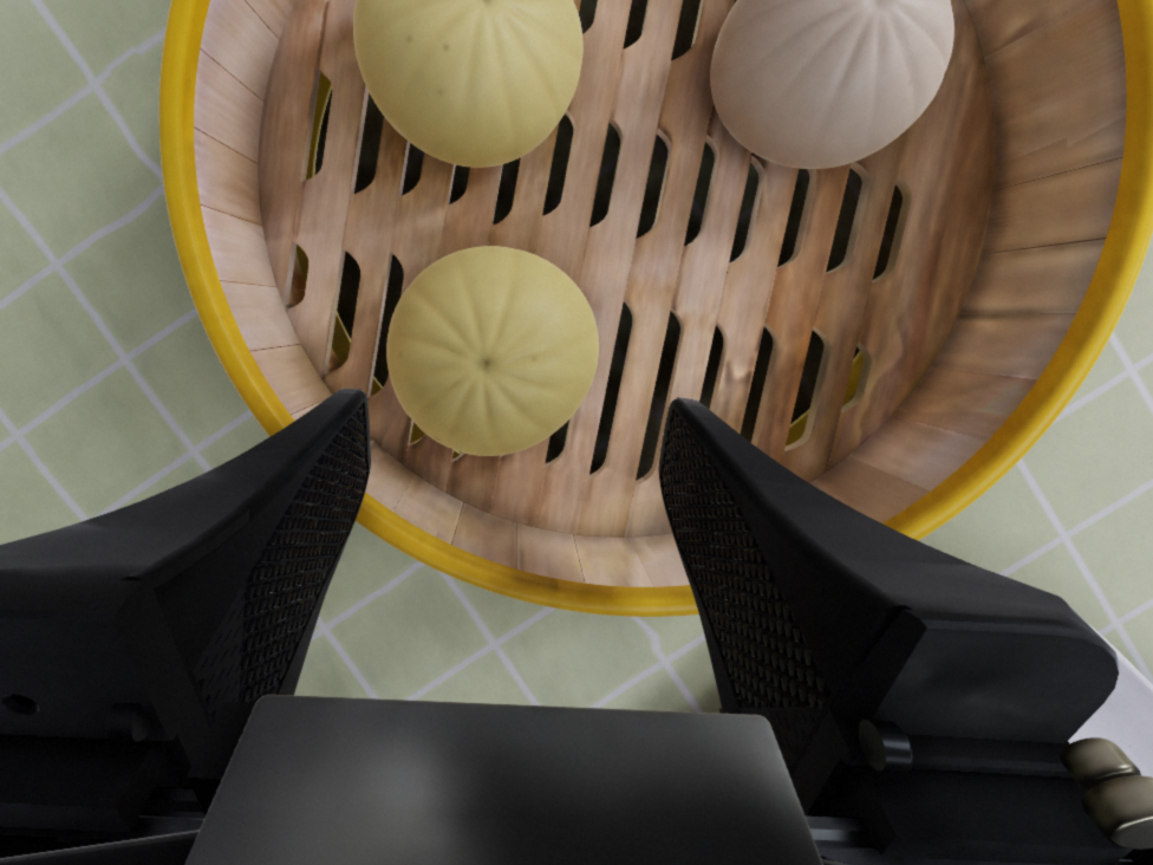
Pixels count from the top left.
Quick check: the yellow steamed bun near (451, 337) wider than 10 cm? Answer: no
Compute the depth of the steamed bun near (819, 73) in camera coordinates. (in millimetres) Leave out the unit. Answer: 118
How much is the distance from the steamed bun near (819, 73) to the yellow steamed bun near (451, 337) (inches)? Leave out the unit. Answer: 4.0
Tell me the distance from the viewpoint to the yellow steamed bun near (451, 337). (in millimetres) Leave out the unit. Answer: 122
